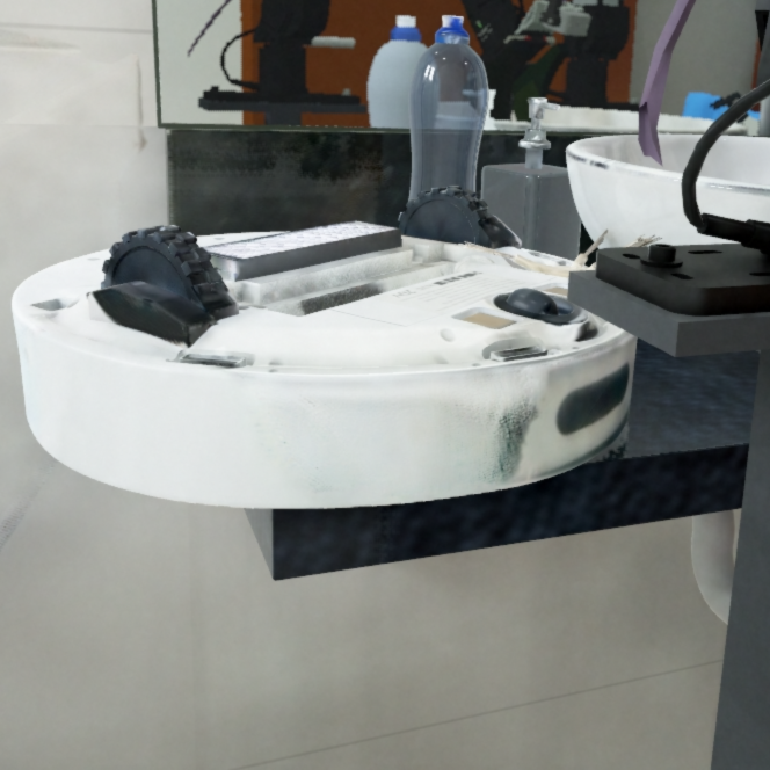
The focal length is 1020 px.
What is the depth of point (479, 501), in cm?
51.5
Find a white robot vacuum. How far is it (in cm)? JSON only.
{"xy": [271, 391], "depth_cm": 44.1}
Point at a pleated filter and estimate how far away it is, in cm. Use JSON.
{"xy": [304, 255], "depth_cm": 59.8}
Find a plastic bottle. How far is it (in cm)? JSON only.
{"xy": [450, 144], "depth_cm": 81.9}
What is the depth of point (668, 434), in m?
0.58
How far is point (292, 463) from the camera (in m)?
0.45
